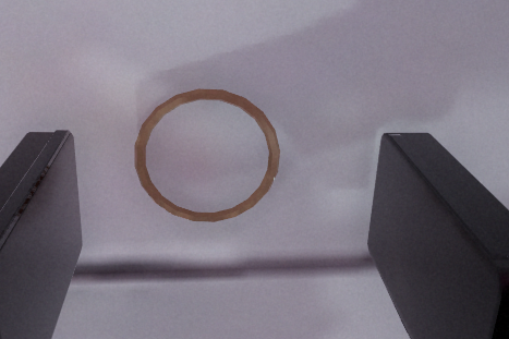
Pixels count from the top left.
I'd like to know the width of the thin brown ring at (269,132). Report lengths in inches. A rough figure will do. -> About 1 inch across.
